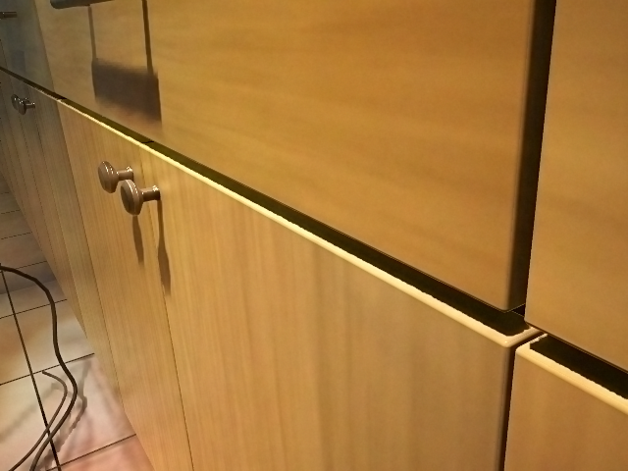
the spot at [500, 147] z-depth:
16 cm
the spot at [349, 54] z-depth:
21 cm
the spot at [474, 119] z-depth:
17 cm
the spot at [544, 197] z-depth:
15 cm
the spot at [66, 456] z-depth:
108 cm
the spot at [41, 27] z-depth:
76 cm
the spot at [268, 308] z distance from camera:
33 cm
